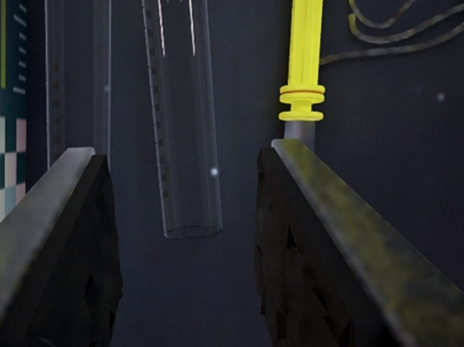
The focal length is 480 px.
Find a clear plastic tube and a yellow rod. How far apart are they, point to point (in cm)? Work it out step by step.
Clear plastic tube: pixel (197, 184), depth ≈ 14.2 cm
Yellow rod: pixel (299, 93), depth ≈ 14.3 cm
Gap across the image ≈ 4.0 cm
Depth gap = 14.3 - 14.2 = 0.1 cm
Total distance = √(gap across the image² + depth gap²) = √(4.0² + 0.1²) = 4.0 cm
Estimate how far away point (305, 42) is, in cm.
14.3
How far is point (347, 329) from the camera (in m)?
0.034
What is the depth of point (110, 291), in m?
0.068
